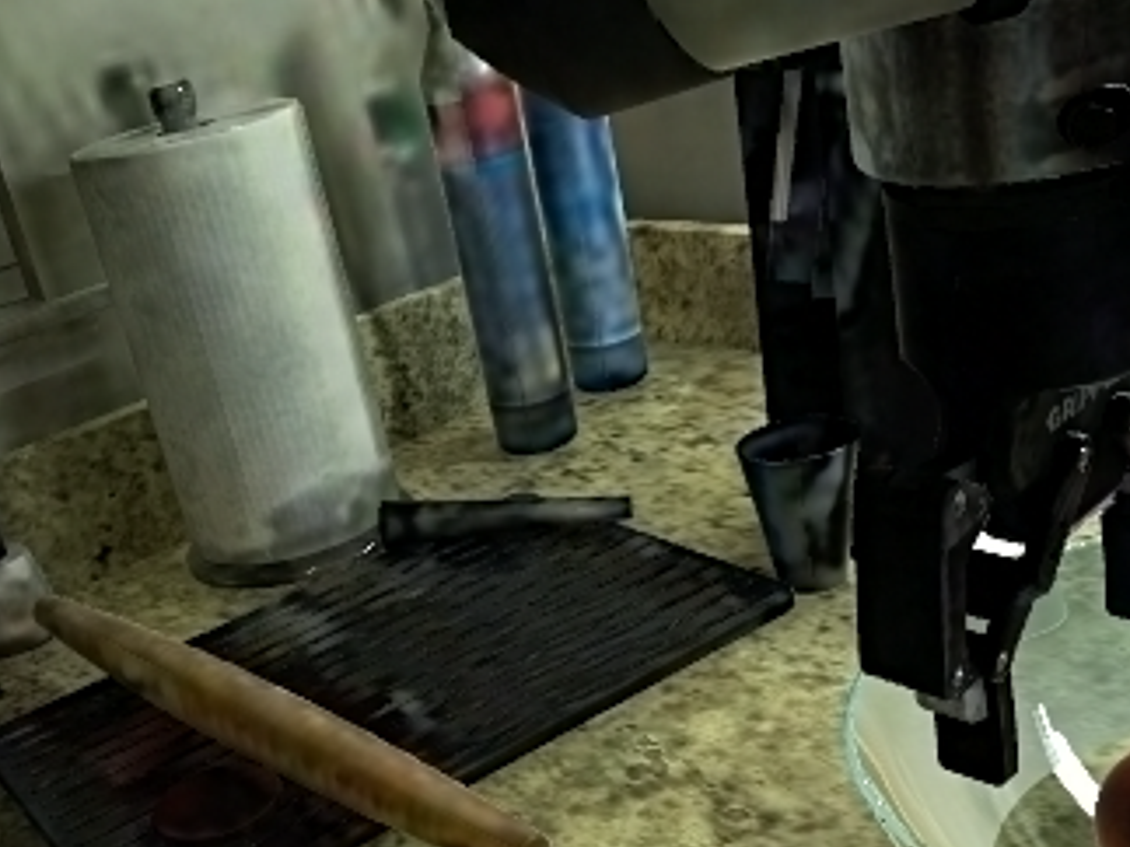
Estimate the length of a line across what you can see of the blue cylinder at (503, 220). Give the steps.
True size ≈ 6.5 cm
Endpoints: (451, 232), (538, 213)
Size in the image = √((538 − 451)² + (232 − 213)²) = 89 px
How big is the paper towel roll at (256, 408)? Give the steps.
True size ≈ 28.7 cm
Endpoints: (185, 133), (295, 559)
Size in the image = √((295 − 185)² + (559 − 133)²) = 440 px
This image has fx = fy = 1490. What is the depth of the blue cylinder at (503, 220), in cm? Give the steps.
Depth = focal length × true size / size in the image = 1490 × 6.5 / 89 = 108.8 cm
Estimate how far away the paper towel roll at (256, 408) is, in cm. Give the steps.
Depth = focal length × true size / size in the image = 1490 × 28.7 / 440 = 97.2 cm
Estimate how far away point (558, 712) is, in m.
0.78
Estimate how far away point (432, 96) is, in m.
1.05
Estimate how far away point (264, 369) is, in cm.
97.4
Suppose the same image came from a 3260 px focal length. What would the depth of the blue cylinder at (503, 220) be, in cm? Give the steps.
Depth = focal length × true size / size in the image = 3260 × 6.5 / 89 = 238.1 cm
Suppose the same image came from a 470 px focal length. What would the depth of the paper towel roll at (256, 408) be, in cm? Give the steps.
Depth = focal length × true size / size in the image = 470 × 28.7 / 440 = 30.7 cm
